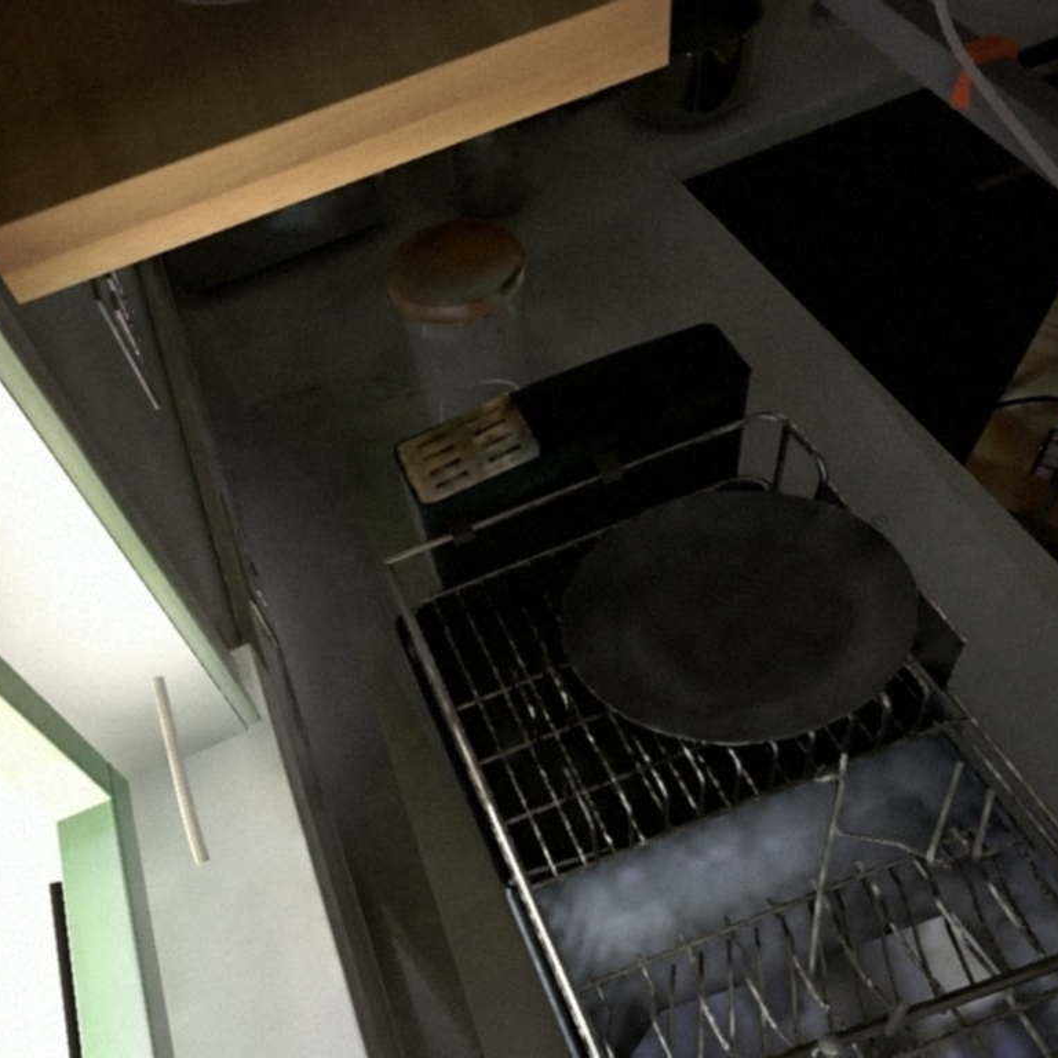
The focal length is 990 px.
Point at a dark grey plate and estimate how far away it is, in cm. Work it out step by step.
Position in the image: (766, 584)
Edge pixels: (559, 617), (920, 617)
Size in the image = 920 - 559 = 361 px
Actual size ≈ 22.8 cm
Distance from the camera = focal length · actual size / size in the image = 990 · 22.8 / 361 = 62.5 cm
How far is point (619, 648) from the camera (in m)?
0.692
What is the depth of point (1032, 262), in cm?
163.7
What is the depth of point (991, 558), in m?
0.820
